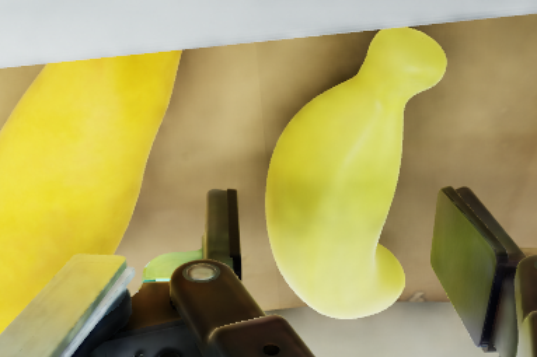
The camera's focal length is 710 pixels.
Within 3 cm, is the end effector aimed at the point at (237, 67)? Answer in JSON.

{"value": false}

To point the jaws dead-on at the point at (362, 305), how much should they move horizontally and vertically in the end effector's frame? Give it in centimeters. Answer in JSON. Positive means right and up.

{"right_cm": 1.1, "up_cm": -3.1}

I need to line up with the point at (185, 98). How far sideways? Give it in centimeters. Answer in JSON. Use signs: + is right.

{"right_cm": -3.6}

